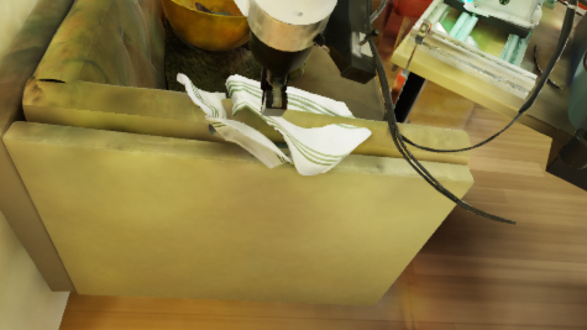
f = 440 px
**Question:** Find the depth of the striped towel @ (330, 143).
**Answer:** 0.755 meters

**Question:** At what distance from the camera does point (582, 172) appear?
**Answer:** 0.966 meters

**Question:** Find the distance between point (344, 223) and the camera.
**Answer:** 0.880 meters

**Question:** Is point (190, 193) further away from the camera than point (216, 84)?
**Answer:** no

